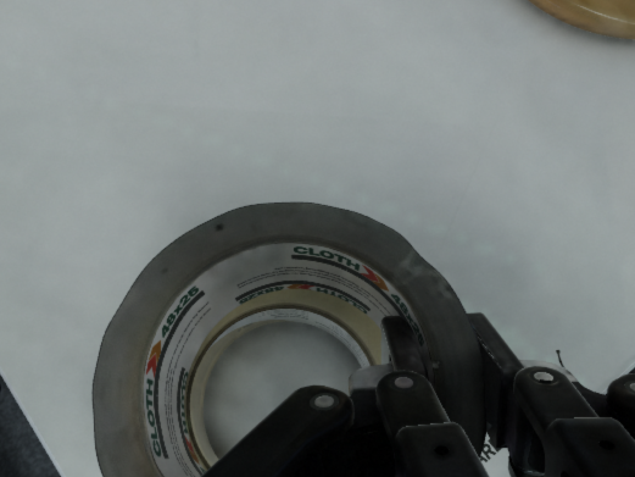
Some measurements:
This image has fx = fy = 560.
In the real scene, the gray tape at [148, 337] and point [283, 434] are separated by 2.2 in, point to point.
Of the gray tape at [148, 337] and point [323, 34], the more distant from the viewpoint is point [323, 34].
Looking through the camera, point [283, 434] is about 4.2 in away.
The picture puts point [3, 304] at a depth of 10.5 in.
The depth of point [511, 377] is 5.2 in.
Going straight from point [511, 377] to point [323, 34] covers 9.7 in.
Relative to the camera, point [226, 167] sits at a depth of 11.5 in.
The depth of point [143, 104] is 12.0 in.
